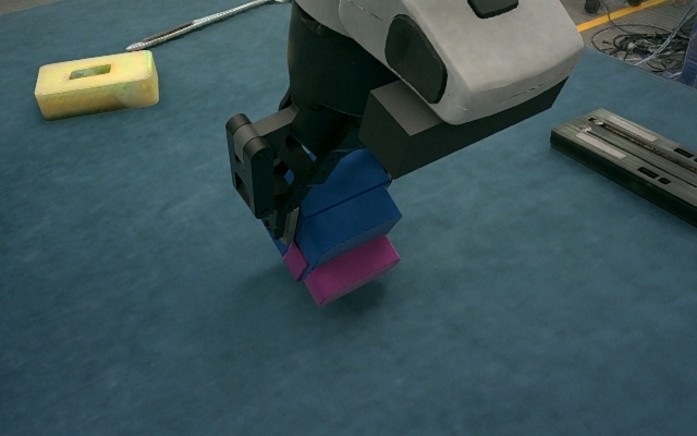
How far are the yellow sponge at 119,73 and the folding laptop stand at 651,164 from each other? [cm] Around 49.5 centimeters
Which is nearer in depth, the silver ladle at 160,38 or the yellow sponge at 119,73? The yellow sponge
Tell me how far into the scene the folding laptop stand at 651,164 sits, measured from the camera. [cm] Around 51.0 centimeters
